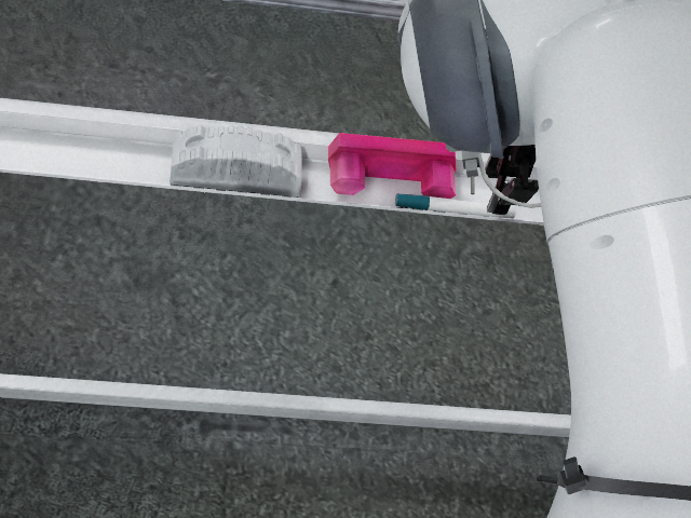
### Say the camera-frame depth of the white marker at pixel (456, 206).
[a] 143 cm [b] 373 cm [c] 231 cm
a

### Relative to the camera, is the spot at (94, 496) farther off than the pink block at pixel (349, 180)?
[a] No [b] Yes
b

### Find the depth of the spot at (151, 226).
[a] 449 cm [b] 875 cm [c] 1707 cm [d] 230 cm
d

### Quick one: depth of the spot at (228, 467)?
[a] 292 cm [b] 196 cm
b

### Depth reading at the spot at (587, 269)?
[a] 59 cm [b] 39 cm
a

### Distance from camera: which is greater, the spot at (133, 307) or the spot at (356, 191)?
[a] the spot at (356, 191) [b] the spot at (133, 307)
b

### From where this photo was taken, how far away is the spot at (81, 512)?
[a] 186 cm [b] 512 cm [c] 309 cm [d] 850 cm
a

